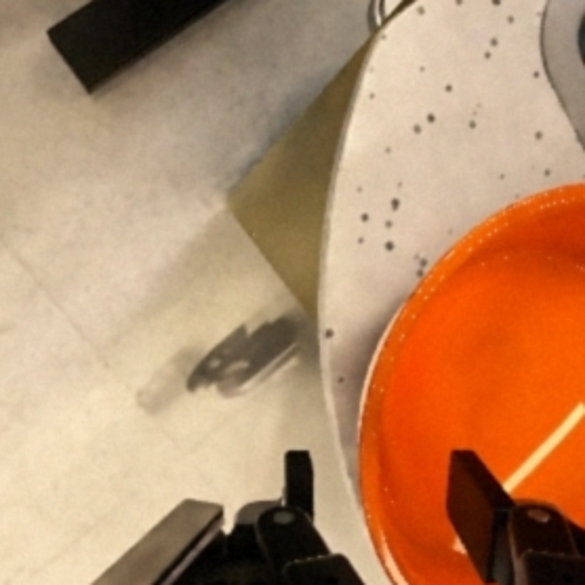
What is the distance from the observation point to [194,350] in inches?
29.44

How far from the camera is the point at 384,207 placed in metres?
0.205

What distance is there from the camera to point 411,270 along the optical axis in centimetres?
20.8

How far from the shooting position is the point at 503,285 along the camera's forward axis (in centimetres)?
21.4

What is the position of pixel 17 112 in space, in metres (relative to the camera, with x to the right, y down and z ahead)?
(-0.315, -0.195, 0.702)

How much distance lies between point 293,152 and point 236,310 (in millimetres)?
346

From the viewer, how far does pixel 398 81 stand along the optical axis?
0.207 metres

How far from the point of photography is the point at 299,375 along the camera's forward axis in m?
0.784

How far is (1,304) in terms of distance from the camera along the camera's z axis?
2.266 feet

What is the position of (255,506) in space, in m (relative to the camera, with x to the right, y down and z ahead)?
(-0.009, 0.053, 0.132)

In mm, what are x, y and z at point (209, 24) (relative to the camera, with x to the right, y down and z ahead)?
(-100, -315, 760)

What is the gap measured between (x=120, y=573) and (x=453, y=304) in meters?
0.153

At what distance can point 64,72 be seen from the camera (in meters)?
0.716

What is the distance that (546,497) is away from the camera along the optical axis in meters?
0.220
